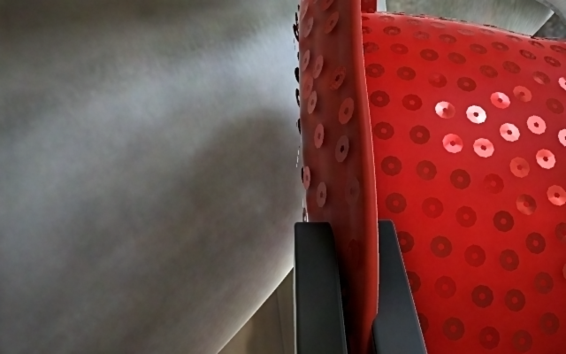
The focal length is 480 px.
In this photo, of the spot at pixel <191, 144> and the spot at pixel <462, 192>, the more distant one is the spot at pixel <191, 144>.
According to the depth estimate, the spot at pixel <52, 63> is 0.159 m from the camera.
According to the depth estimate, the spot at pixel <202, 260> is 0.213 m from the camera.
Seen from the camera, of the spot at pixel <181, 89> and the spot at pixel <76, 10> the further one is the spot at pixel <181, 89>.
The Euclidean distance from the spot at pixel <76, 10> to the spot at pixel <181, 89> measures 0.048 m.
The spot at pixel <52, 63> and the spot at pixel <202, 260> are 0.101 m apart.
